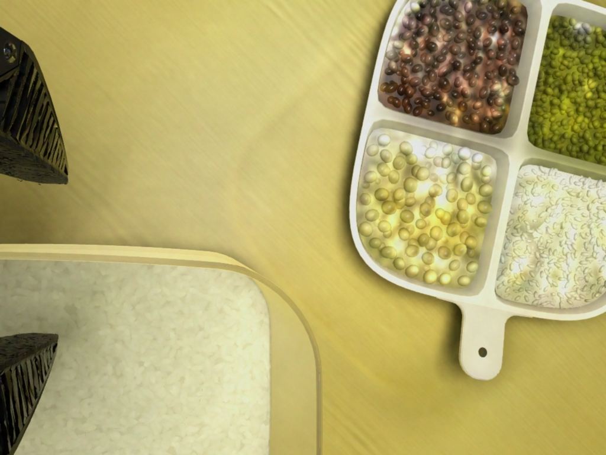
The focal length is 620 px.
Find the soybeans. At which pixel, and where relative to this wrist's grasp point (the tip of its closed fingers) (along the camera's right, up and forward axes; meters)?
(419, 256), offset (0.138, -0.005, 0.113)

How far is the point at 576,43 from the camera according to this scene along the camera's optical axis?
323 mm

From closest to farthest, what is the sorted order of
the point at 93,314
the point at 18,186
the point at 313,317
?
the point at 93,314 < the point at 18,186 < the point at 313,317

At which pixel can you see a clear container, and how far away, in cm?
[302,370], 21.3 cm

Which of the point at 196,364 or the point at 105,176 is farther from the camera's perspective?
the point at 105,176

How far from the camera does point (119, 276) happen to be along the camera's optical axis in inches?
9.99

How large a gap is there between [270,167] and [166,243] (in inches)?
2.48

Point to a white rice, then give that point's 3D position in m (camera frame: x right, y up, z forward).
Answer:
[565, 191], at (0.137, 0.019, 0.322)

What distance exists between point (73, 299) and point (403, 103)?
17.8cm

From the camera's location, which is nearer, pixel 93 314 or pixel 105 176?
pixel 93 314

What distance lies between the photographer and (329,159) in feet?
1.02

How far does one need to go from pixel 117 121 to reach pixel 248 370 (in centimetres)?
13.2

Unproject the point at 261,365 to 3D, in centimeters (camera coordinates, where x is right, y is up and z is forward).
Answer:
(-1.9, -6.2, 28.0)

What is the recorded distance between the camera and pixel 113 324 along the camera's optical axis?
0.840ft

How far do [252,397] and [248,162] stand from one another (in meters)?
0.11

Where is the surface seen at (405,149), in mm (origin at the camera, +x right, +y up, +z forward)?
(51, 38, 303)

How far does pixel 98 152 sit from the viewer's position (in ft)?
0.96

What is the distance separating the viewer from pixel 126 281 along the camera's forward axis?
25.5 centimetres

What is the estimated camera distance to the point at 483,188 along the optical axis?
312 mm

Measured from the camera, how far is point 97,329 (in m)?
0.26
